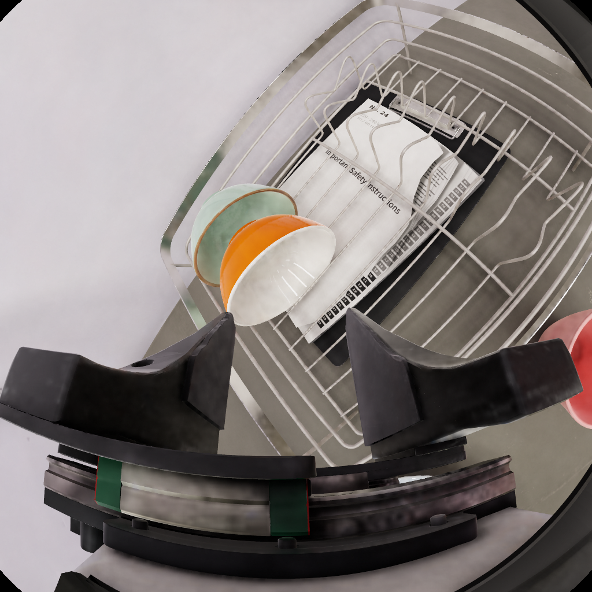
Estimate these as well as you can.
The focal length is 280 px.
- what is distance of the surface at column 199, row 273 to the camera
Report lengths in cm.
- Approximately 25.2cm.
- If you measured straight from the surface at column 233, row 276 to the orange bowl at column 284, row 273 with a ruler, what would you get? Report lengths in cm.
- Approximately 10.5cm.
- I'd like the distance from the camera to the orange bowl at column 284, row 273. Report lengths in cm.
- Approximately 29.8cm.
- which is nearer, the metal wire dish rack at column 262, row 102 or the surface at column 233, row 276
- The surface at column 233, row 276.
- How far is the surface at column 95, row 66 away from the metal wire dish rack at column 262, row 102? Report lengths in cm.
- Approximately 17.3cm.
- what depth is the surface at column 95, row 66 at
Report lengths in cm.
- Approximately 13.4cm.
